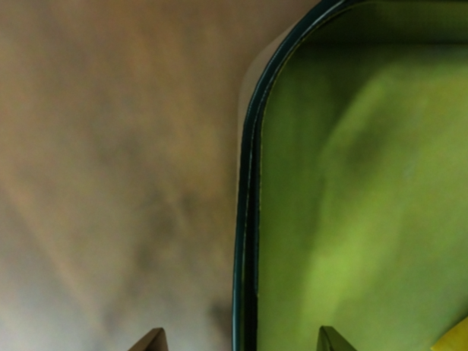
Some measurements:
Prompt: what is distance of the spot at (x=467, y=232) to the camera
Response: 11.9 centimetres

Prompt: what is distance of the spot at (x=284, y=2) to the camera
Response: 8.9 centimetres

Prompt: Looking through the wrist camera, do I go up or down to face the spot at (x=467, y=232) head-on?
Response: up

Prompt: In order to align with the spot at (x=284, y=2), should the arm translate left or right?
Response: right

